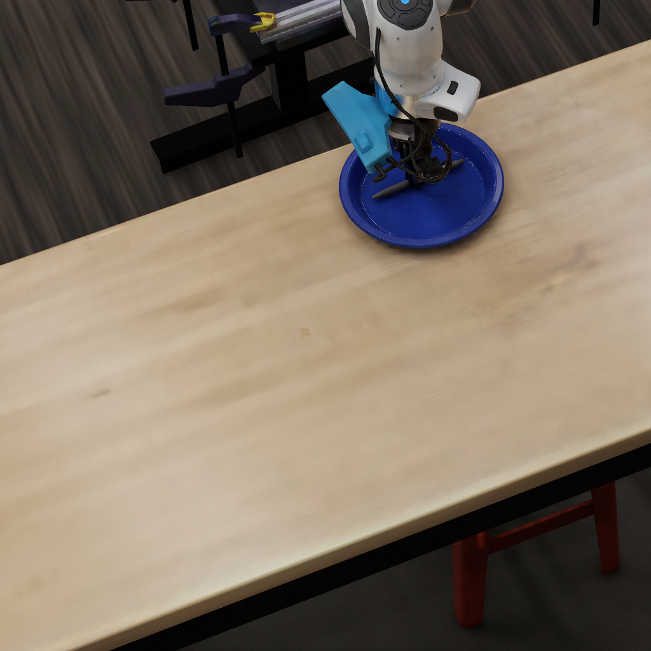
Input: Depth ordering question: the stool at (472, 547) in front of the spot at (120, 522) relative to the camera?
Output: nope
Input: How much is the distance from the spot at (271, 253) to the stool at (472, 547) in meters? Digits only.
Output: 0.80
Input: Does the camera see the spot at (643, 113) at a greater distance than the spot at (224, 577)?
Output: yep
